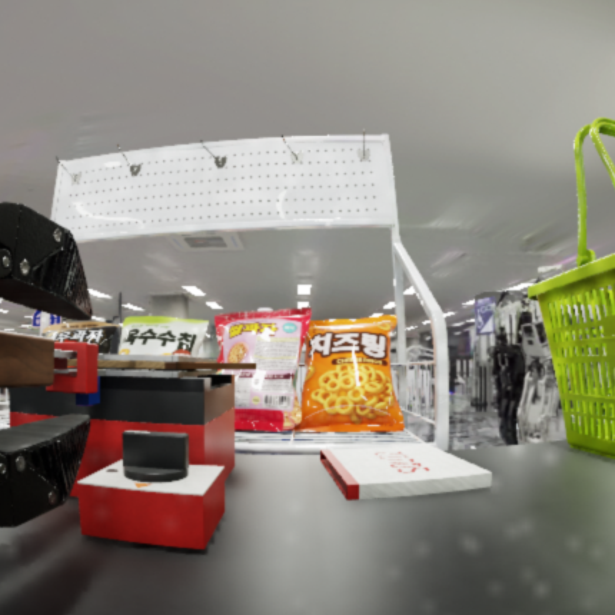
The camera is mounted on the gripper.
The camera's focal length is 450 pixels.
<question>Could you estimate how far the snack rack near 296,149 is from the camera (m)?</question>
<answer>0.824 meters</answer>
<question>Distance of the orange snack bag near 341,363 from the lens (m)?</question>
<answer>0.681 meters</answer>
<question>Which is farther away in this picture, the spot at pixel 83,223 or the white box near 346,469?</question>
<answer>The spot at pixel 83,223</answer>
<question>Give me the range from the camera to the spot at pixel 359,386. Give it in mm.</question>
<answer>652 millimeters</answer>
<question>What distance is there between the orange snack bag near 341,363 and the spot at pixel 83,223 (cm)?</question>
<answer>57.3 centimeters</answer>
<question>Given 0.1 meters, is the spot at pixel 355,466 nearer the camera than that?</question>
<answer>No</answer>
